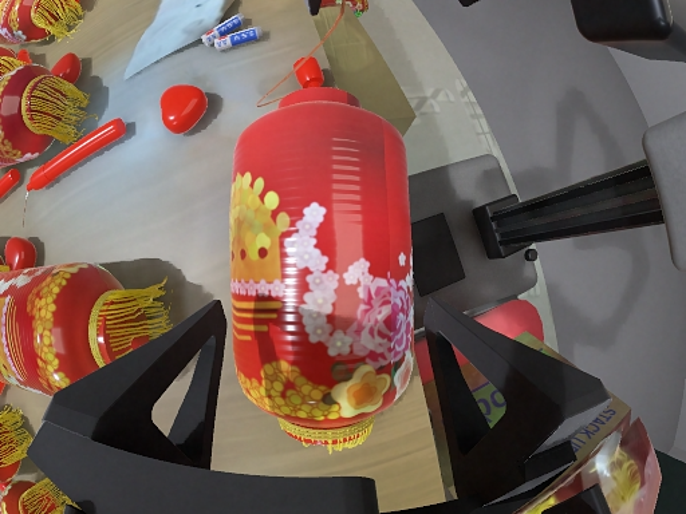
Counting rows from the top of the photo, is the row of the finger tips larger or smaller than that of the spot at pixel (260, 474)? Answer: Smaller
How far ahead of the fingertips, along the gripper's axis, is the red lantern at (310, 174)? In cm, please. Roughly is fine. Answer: Approx. 4 cm
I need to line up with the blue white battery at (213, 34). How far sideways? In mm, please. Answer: 107 mm left
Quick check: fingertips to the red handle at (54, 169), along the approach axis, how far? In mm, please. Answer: Approx. 144 mm
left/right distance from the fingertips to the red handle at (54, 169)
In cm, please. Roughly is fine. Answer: 28 cm left
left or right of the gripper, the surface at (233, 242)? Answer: Left
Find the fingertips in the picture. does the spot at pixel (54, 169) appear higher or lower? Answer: Higher
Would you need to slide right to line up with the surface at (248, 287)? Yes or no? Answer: No
